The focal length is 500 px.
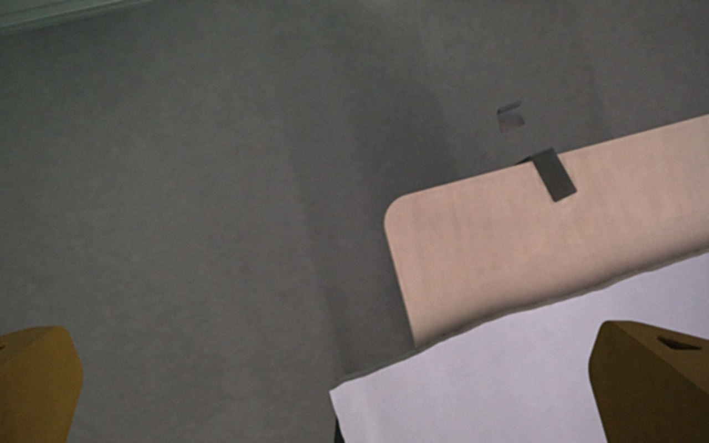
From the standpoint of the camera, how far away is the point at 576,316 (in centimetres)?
40.1

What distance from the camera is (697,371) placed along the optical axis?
0.071 metres

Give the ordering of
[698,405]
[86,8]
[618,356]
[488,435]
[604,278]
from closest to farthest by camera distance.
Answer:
[698,405] < [618,356] < [488,435] < [604,278] < [86,8]

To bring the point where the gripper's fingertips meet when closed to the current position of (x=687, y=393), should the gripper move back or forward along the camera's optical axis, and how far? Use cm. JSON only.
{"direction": "back", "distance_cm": 2.5}

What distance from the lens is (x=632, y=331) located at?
0.085m

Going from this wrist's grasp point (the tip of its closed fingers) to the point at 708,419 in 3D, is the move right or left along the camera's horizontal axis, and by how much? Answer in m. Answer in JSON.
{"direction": "right", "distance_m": 0.049}

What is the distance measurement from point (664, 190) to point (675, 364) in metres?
0.416

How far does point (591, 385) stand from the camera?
0.319 ft

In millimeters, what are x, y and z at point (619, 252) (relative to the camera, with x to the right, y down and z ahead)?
(223, 26, 423)

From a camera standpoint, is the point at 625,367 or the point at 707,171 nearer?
the point at 625,367

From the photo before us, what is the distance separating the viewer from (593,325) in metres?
0.401

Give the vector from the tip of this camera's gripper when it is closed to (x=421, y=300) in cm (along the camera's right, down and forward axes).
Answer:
(5.9, 4.4, 32.7)

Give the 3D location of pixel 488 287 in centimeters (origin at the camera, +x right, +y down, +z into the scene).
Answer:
(11.2, 5.5, 42.2)

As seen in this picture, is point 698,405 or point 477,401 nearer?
point 698,405

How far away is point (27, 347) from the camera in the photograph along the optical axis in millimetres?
79

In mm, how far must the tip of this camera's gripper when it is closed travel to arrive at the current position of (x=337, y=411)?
330

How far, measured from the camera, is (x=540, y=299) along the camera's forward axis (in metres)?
0.422

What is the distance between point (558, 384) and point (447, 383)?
0.087 metres

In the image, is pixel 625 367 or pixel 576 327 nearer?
pixel 625 367

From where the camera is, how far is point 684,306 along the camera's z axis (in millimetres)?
401

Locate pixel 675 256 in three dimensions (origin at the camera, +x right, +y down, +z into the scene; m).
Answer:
(0.270, 0.030, 0.423)

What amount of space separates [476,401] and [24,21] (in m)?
1.132

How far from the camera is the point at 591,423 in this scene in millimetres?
397

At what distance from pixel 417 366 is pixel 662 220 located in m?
0.241

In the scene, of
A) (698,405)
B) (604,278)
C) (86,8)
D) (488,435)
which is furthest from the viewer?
(86,8)

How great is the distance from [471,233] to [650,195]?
6.11 inches

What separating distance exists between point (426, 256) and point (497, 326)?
0.079m
